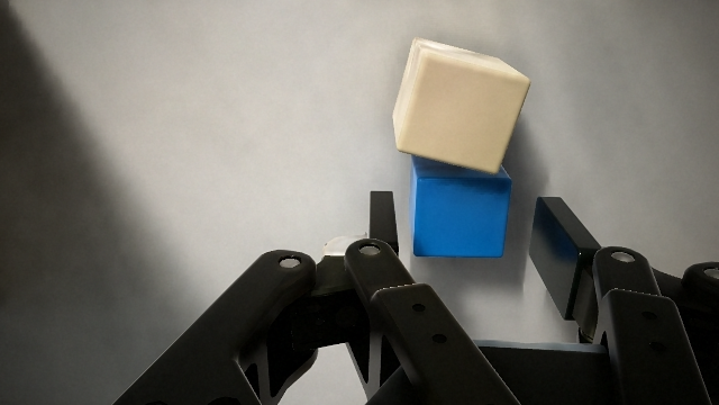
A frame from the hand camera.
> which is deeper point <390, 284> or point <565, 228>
Point <565, 228> is further.
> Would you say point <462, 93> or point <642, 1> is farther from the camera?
Point <642, 1>, it's more distant.
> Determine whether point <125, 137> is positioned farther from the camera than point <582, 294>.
yes
